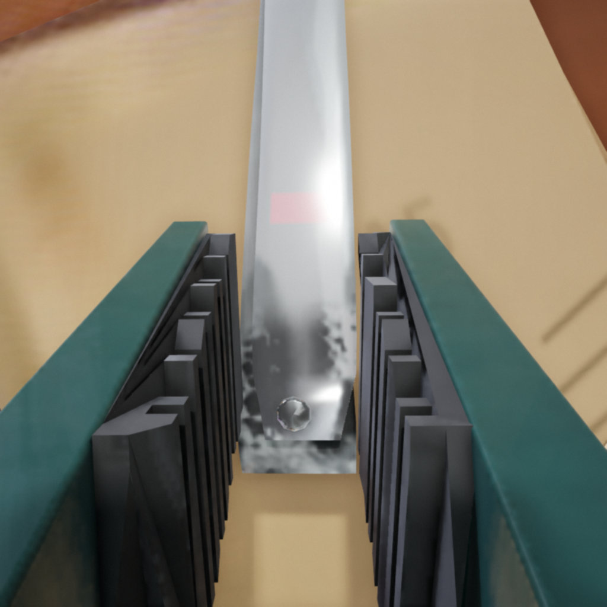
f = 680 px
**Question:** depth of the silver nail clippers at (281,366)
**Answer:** 84 mm.

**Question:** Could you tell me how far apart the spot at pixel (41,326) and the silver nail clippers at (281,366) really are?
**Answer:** 51 mm.

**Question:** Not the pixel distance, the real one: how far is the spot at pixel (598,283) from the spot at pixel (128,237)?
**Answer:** 81 mm.

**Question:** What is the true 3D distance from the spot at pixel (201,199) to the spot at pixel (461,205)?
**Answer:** 46 mm.

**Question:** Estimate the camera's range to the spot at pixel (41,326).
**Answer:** 115 mm.

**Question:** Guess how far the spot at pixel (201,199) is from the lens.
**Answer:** 119 mm.

